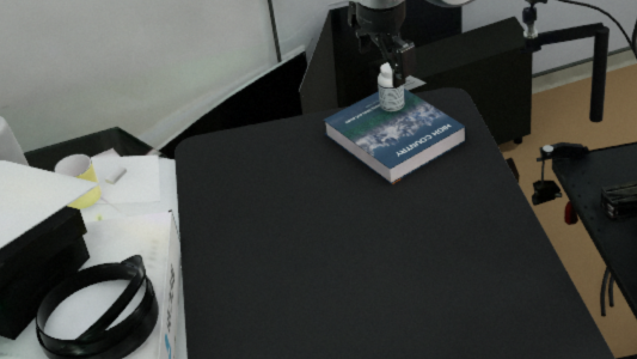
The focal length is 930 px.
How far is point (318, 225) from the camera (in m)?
1.855
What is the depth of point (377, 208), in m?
1.874
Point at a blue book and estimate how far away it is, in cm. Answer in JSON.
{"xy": [378, 143], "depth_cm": 197.9}
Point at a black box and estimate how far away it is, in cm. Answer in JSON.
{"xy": [63, 229], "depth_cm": 161.7}
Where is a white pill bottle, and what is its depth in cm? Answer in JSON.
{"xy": [392, 101], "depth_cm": 204.5}
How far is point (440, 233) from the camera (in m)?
1.793
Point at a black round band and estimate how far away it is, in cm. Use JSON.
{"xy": [109, 341], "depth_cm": 149.6}
